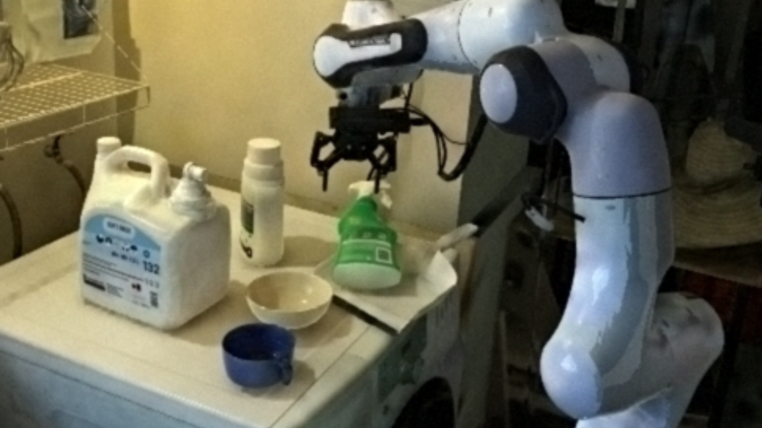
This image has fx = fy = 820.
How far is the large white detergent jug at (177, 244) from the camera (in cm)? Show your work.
Real span ~ 24.7 cm
Edges: (80, 219), (231, 258)
Apparent span = sqrt((231 - 80)**2 + (258 - 219)**2) = 156 px
Depth = focal length * real span / apparent span = 820 * 24.7 / 156 = 129.8 cm
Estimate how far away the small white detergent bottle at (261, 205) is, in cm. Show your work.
Real span ~ 19.2 cm
Edges: (260, 265), (263, 165)
Apparent span = sqrt((263 - 260)**2 + (265 - 165)**2) = 100 px
Depth = focal length * real span / apparent span = 820 * 19.2 / 100 = 157.4 cm
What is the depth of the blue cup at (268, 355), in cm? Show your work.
Real span ~ 10.2 cm
Edges: (221, 355), (294, 355)
Apparent span = 294 - 221 = 73 px
Depth = focal length * real span / apparent span = 820 * 10.2 / 73 = 114.6 cm
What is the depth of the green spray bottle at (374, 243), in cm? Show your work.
Real span ~ 10.5 cm
Edges: (340, 243), (396, 243)
Apparent span = 396 - 340 = 56 px
Depth = focal length * real span / apparent span = 820 * 10.5 / 56 = 153.8 cm
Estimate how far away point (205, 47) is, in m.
1.947
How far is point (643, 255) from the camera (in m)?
0.898
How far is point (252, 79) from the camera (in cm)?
191.5
